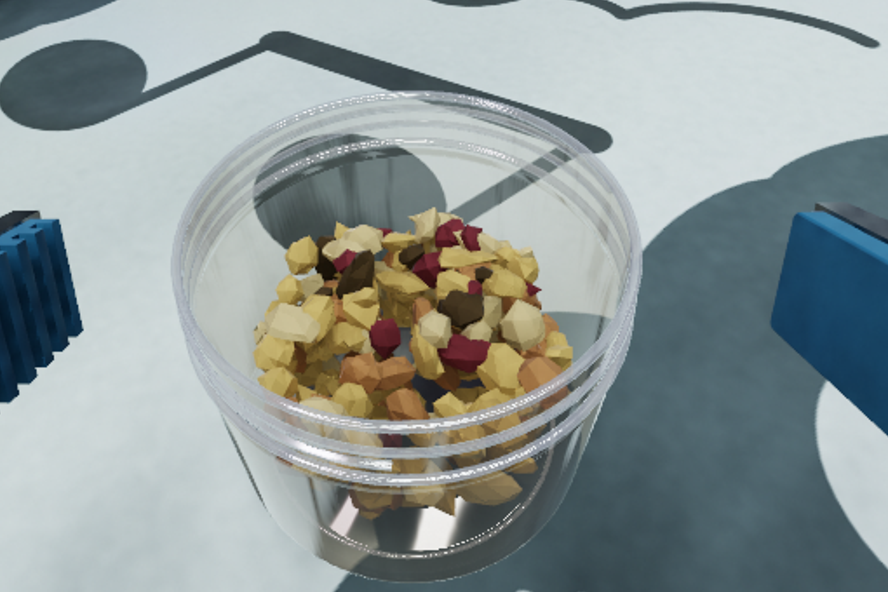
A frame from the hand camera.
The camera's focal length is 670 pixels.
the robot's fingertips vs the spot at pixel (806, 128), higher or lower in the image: lower
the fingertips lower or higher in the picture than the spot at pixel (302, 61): lower
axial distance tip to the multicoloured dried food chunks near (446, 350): 1.4 in
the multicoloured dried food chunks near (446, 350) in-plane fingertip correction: 0.3 in to the right and 1.2 in down
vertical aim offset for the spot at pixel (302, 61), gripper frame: 0.4 in up
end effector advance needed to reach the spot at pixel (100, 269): 4.0 in
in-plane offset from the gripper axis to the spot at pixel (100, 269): 3.7 in to the left and 1.7 in down
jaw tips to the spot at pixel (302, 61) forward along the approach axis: 7.9 in
